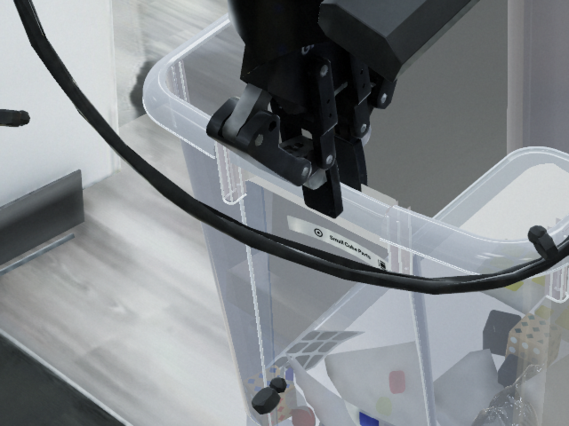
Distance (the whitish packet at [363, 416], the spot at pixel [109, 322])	1.63 m
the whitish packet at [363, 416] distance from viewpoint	0.90 m
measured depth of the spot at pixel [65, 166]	2.66 m
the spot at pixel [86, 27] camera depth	2.55 m
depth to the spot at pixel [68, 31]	2.52 m
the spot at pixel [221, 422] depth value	2.27 m
